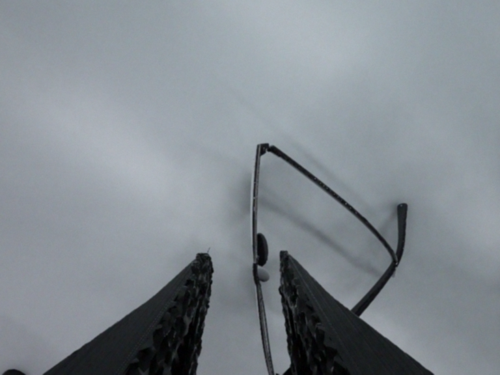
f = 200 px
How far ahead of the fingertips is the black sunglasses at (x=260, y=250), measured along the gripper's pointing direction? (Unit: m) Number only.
0.029
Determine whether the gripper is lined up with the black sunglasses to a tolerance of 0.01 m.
no
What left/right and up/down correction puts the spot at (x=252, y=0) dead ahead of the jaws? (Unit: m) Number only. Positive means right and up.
(0.004, 0.131)
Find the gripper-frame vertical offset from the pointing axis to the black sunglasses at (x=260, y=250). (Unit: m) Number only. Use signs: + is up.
-0.018
